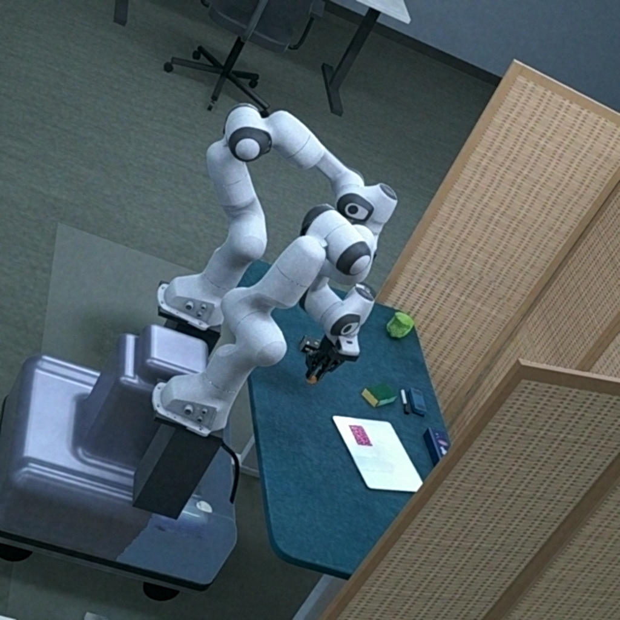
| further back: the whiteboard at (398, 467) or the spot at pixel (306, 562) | The whiteboard at (398, 467). |
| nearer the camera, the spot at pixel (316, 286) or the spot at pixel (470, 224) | The spot at pixel (316, 286). |
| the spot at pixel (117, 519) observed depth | 12.5ft. |
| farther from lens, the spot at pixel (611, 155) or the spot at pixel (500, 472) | The spot at pixel (611, 155). |
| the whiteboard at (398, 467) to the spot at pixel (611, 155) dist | 4.3ft. |
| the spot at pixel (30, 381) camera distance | 13.3ft. |
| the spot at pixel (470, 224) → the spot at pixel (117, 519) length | 5.3ft. |
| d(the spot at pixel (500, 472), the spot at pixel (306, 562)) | 2.6ft. |
